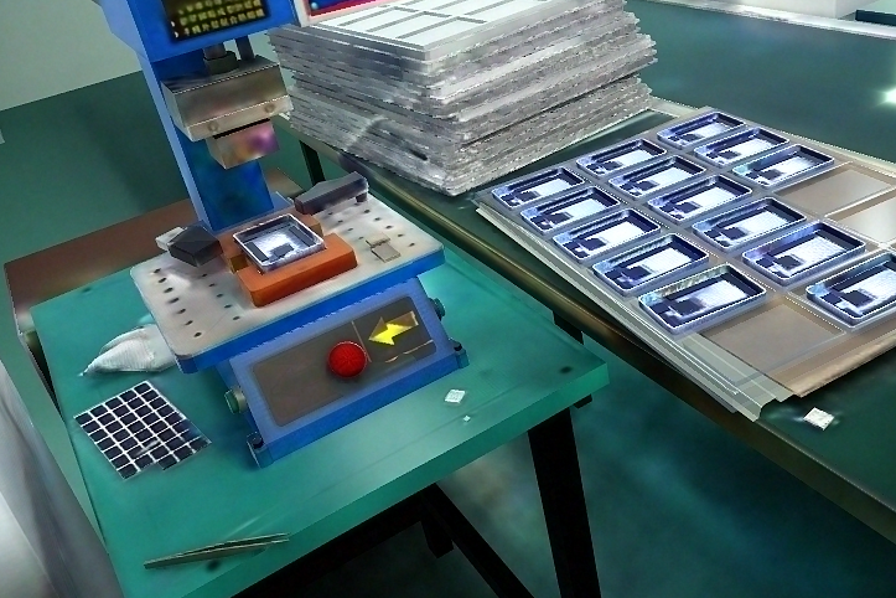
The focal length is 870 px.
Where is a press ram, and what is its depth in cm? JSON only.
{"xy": [236, 125], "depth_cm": 80.1}
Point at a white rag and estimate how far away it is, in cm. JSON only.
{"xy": [146, 341], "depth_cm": 96.5}
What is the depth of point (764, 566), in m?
1.498
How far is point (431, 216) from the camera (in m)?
1.104
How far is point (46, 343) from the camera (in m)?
1.045
